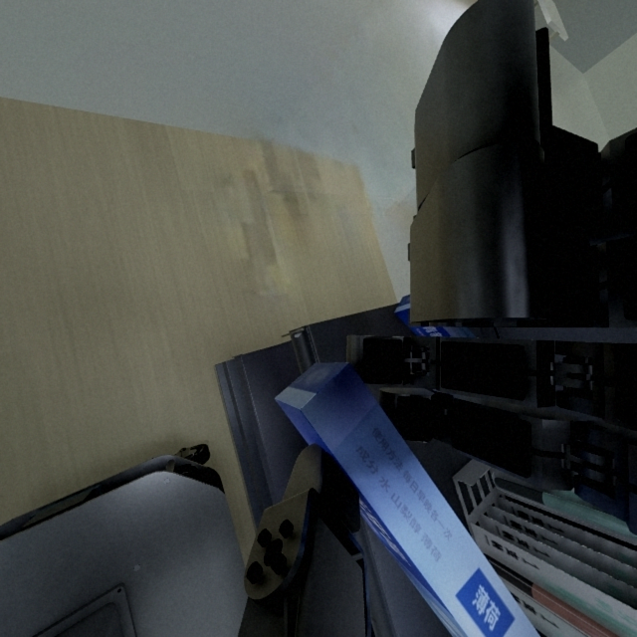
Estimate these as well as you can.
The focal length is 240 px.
I need to know: is the slotted rack near column 468, row 472 over 0.14 m from the camera?
a) No
b) Yes
Answer: b) Yes
How far back from the lens is the spot at column 571, row 479?
a) 0.145 m
b) 0.055 m
c) 0.089 m
Answer: c) 0.089 m
Tell me which of the spot at column 597, row 384 and the spot at column 151, row 545 sits nearer to the lens.
a) the spot at column 597, row 384
b) the spot at column 151, row 545
Answer: a) the spot at column 597, row 384
Which one is closer to the lens, the spot at column 380, row 415 or the spot at column 40, row 629, in this image?
a) the spot at column 380, row 415
b) the spot at column 40, row 629
Answer: a) the spot at column 380, row 415
Depth check: which is nearer the camera, the spot at column 327, row 442 or the spot at column 615, row 561?
a) the spot at column 327, row 442
b) the spot at column 615, row 561
Answer: a) the spot at column 327, row 442
